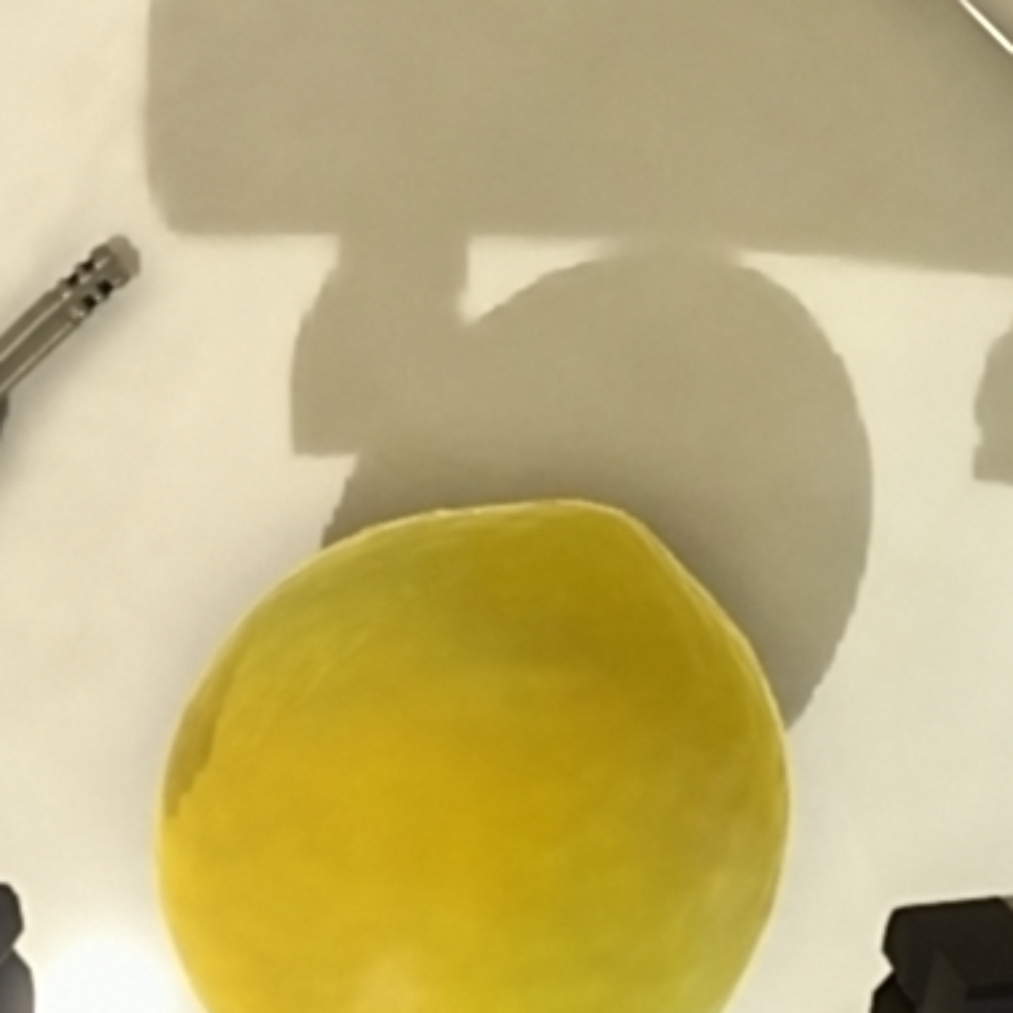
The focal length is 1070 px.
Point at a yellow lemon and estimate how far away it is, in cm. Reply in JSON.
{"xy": [594, 765], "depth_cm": 9.0}
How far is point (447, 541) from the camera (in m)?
0.10
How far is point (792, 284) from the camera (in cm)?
13.6
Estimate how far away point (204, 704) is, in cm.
10.4
